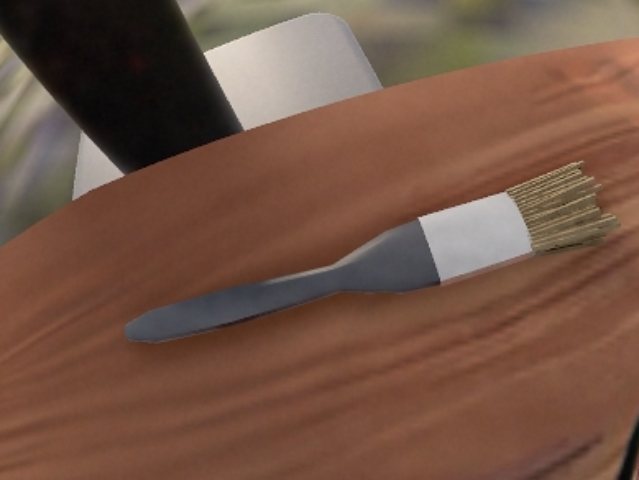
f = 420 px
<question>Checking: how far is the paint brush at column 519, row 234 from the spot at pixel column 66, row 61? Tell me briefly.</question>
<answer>Roughly 287 mm in a straight line.</answer>
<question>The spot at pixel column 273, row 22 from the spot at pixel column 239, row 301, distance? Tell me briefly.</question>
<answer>Around 1113 mm, point to point.</answer>
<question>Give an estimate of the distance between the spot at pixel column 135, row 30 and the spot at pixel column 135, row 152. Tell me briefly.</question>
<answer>I get 108 mm.</answer>
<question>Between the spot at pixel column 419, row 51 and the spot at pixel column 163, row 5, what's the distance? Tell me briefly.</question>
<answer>Roughly 751 mm in a straight line.</answer>
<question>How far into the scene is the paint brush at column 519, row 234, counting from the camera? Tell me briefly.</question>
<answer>Maybe 125 mm.</answer>
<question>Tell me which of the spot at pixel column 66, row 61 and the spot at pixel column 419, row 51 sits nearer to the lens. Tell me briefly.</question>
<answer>The spot at pixel column 66, row 61, it seems.</answer>
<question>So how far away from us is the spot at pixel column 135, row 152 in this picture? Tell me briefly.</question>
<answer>Somewhere near 326 mm.</answer>
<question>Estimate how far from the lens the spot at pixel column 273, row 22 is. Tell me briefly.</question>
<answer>I'd estimate 1056 mm.</answer>
